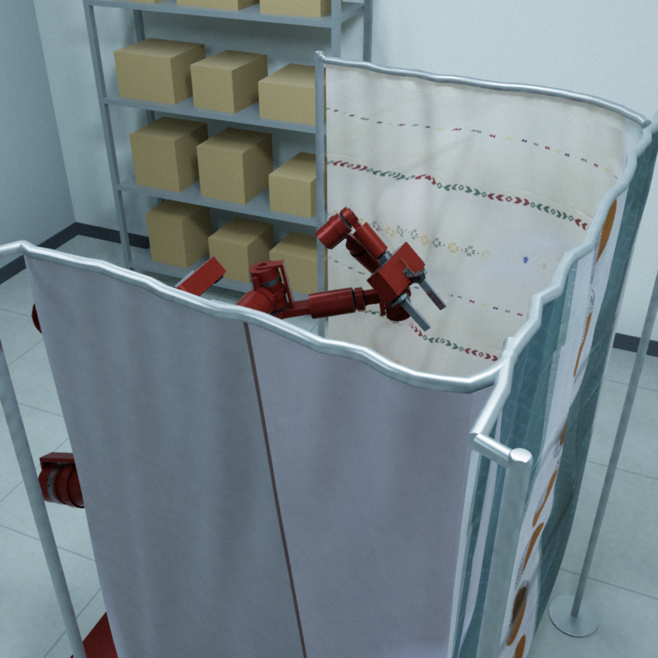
less depth (the surface at column 74, row 518 vs the surface at column 340, row 235) - The surface at column 340, row 235
less depth (the surface at column 318, row 213 vs the surface at column 655, row 455) - The surface at column 318, row 213
less depth (the surface at column 10, row 619 vs the surface at column 306, row 304) - The surface at column 306, row 304
the surface at column 597, row 631 depth from viewpoint - 2.54 m
